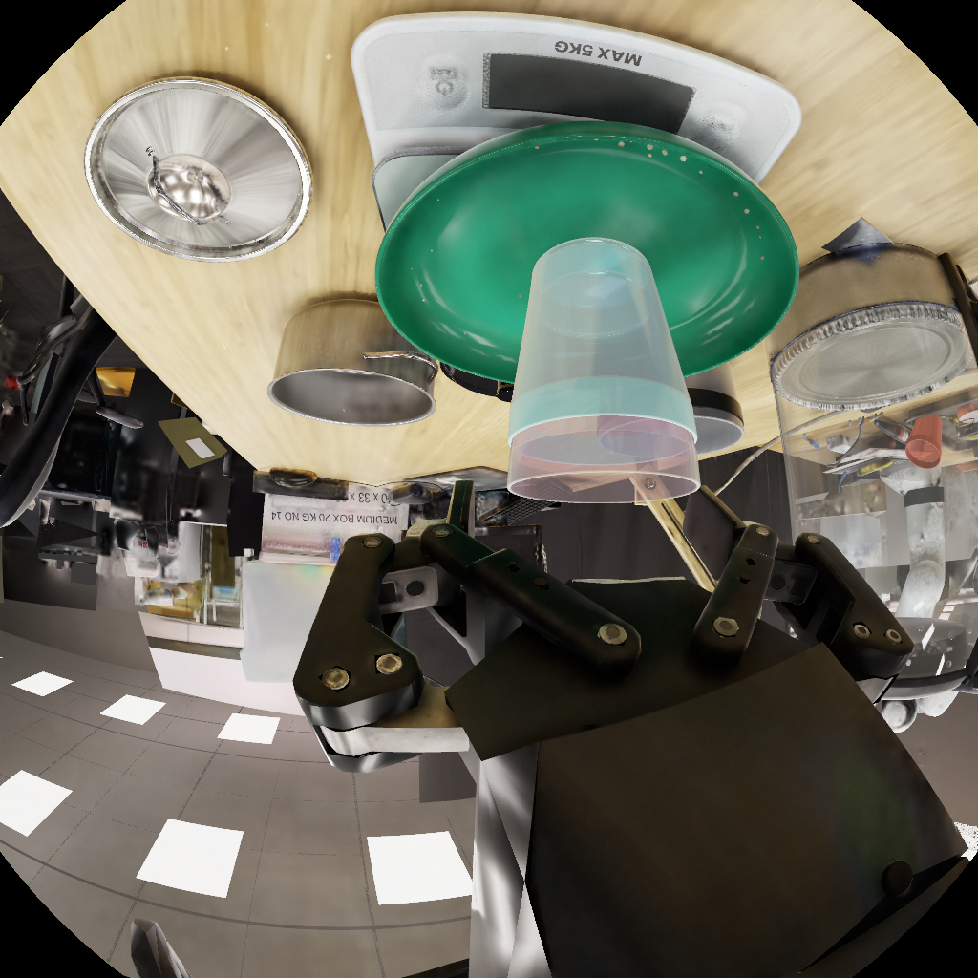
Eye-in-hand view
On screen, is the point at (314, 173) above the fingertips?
yes
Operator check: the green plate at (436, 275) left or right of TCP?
left
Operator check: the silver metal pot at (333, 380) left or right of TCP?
left
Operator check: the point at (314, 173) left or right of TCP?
left
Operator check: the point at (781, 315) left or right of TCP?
right
